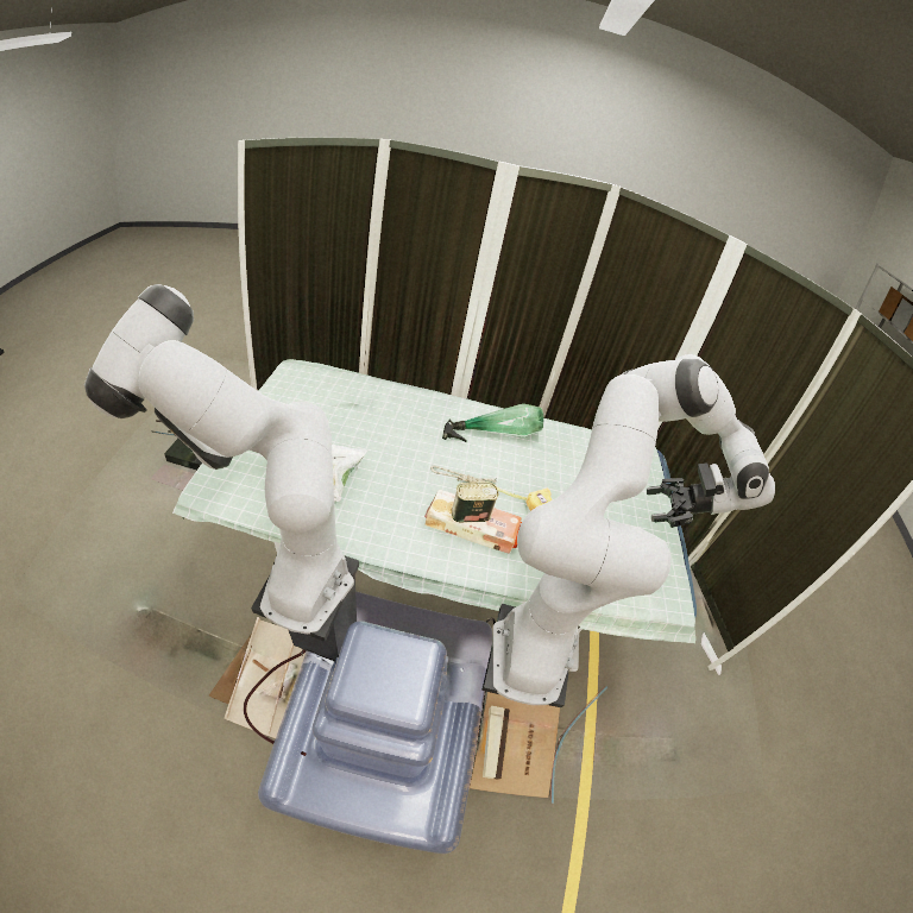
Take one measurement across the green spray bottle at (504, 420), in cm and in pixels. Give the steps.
Real span ≈ 23.9 cm
Edge pixels: (466, 420), (544, 420)
Apparent span = 544 - 466 = 78 px
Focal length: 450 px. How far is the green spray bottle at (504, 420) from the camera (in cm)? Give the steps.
Depth = focal length · real span / apparent span = 450 · 23.9 / 78 = 137.9 cm
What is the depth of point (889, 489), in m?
0.933
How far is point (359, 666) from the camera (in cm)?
78.5
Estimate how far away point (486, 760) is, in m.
1.276
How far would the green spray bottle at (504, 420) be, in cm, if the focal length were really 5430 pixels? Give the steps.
Depth = focal length · real span / apparent span = 5430 · 23.9 / 78 = 1663.8 cm
